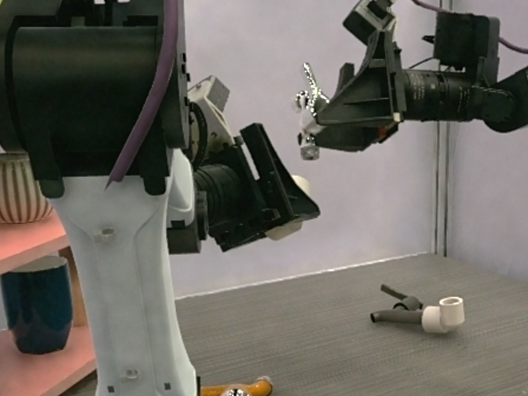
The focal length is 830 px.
Which is more close to camera, the water faucet @ (305, 101) or the white pipe elbow @ (435, 323)?
=> the water faucet
I want the one farther from the camera, the dark blue cup @ (25, 296) or the dark water faucet @ (404, 311).
=> the dark water faucet
how far is it the white pipe elbow @ (435, 323) to the dark blue cup @ (25, 296)
=> 540 millimetres
